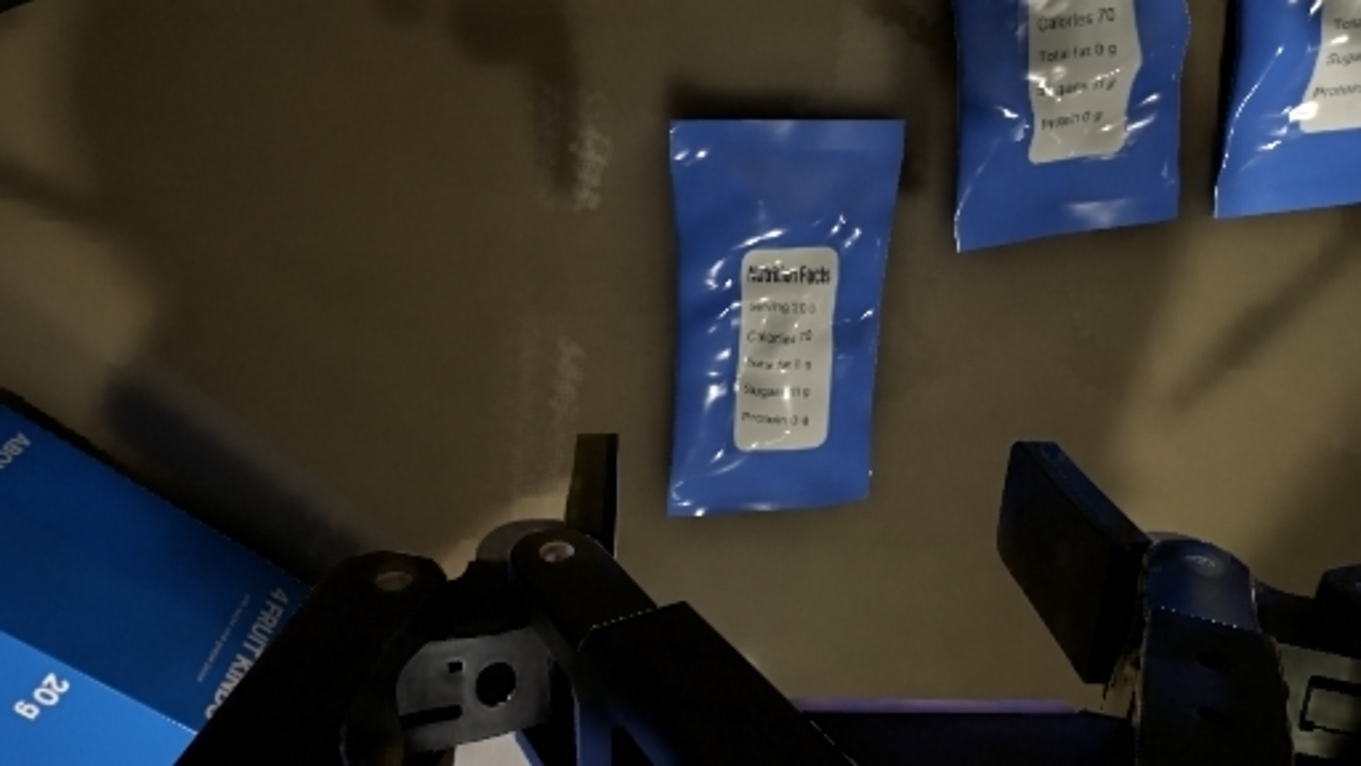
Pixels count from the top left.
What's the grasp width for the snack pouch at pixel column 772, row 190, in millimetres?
approx. 46 millimeters
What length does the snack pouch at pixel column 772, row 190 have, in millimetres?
approx. 89 millimeters
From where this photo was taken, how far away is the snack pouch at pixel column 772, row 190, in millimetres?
approx. 197 millimeters
